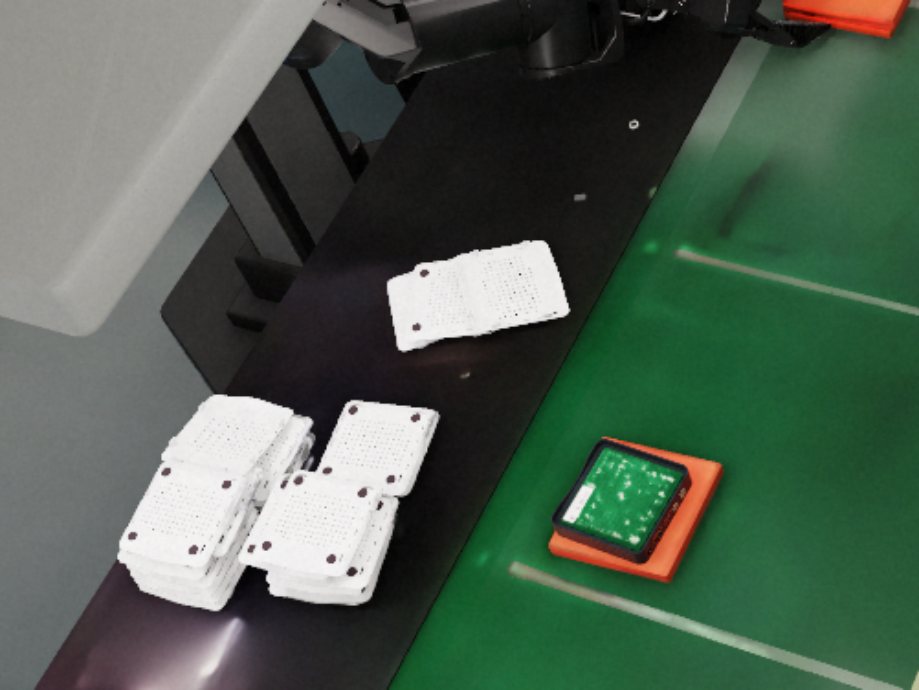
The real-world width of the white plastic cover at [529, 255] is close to 0.10 m.
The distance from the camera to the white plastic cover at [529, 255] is 2.38 m.
